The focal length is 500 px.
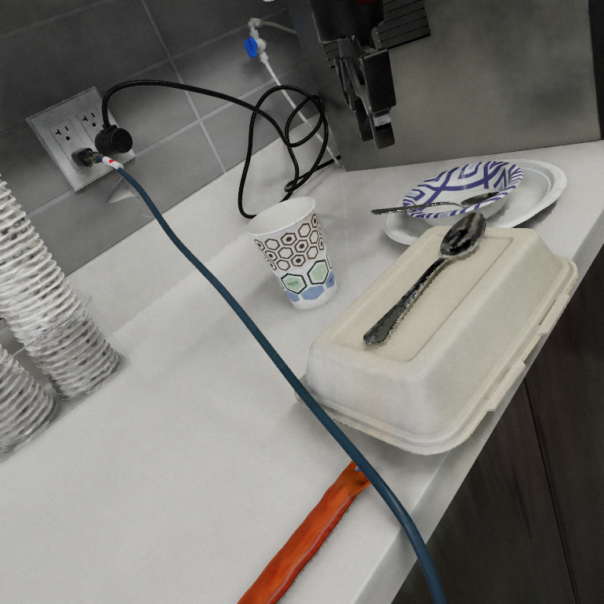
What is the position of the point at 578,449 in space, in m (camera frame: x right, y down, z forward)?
(0.351, 0.187, 0.633)

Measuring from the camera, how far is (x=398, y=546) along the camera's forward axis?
1.072 feet

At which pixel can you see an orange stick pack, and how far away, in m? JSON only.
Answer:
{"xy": [294, 555], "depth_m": 0.327}

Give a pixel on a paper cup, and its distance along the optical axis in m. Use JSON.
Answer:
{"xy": [307, 283], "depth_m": 0.586}

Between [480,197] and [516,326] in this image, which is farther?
[480,197]

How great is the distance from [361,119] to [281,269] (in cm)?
21.6

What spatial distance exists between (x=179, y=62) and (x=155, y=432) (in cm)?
62.6

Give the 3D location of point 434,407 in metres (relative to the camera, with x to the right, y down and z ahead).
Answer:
(0.088, 0.070, 0.332)

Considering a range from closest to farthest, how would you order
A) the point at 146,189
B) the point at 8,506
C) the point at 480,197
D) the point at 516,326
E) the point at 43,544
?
the point at 516,326 → the point at 43,544 → the point at 8,506 → the point at 480,197 → the point at 146,189

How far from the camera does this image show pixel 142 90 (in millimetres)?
799

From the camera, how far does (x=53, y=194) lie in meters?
0.72

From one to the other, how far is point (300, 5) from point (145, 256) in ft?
1.64

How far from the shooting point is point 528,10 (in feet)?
2.10

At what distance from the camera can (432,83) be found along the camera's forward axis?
781mm

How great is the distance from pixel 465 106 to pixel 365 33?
31.5 centimetres

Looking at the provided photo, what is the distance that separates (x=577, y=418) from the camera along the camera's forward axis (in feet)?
2.03

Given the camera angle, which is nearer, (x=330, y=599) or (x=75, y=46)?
(x=330, y=599)

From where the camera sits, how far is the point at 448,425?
0.34 meters

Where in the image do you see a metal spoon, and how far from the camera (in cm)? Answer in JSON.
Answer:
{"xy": [457, 242], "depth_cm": 44.5}

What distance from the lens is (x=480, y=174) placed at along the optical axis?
0.68m
